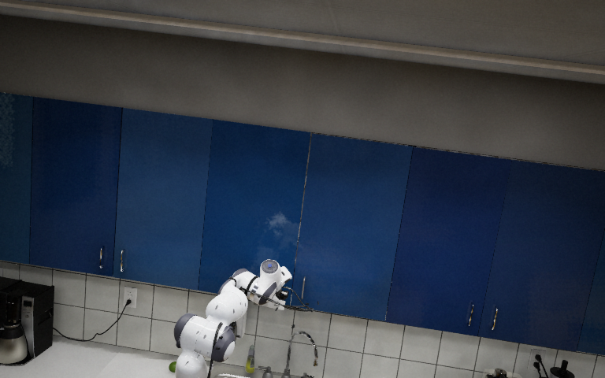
Measured from the camera, the farther of the faucet spout at (288, 358) and the point at (240, 176) is the faucet spout at (288, 358).
From the viewpoint, the point at (514, 360) is farther than the cabinet door at (357, 273) by approximately 1.2 ft.
Taking depth into account, the cabinet door at (357, 273) and the faucet spout at (288, 358) are 2.5 ft apart.
The vector from the cupboard door at (64, 225) to the point at (436, 149) has a length of 6.0 ft.
The depth of the cupboard door at (64, 225) is 8.5 ft.
The distance between the camera and the point at (436, 149) comes out to 7.8 ft.
